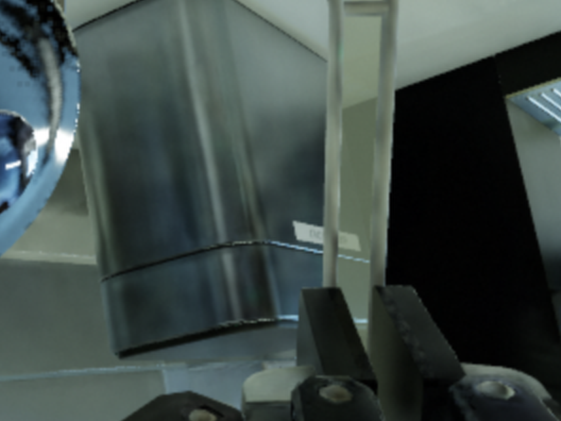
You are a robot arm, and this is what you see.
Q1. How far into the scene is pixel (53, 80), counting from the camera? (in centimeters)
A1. 35.2cm

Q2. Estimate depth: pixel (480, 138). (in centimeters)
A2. 83.5cm

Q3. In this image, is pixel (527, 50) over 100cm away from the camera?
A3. no

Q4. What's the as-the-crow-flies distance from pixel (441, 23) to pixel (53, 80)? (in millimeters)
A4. 453mm

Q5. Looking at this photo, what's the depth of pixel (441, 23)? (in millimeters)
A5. 745mm

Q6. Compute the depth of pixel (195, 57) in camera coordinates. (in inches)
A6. 22.9in

